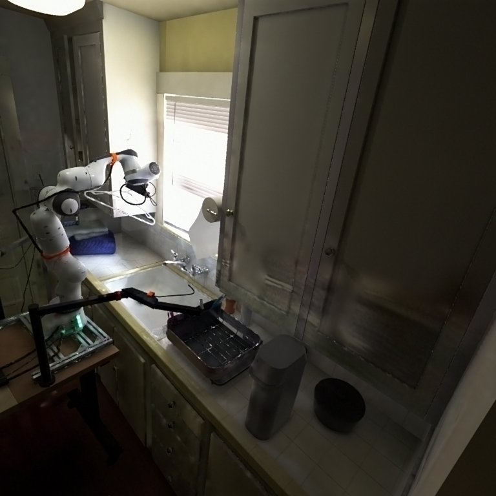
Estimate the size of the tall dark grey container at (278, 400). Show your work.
True span ≈ 39.7 cm
Opposite edges: (256, 438), (287, 334)
Apparent span = √((287 - 256)² + (438 - 334)²) = 109 px
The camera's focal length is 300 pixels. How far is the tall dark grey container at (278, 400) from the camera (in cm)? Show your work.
Depth = focal length · true span / apparent span = 300 · 39.7 / 109 = 109.3 cm
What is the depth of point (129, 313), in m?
1.669
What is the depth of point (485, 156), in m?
0.645
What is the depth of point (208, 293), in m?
1.973
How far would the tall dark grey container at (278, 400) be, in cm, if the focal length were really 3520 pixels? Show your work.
Depth = focal length · true span / apparent span = 3520 · 39.7 / 109 = 1282.1 cm
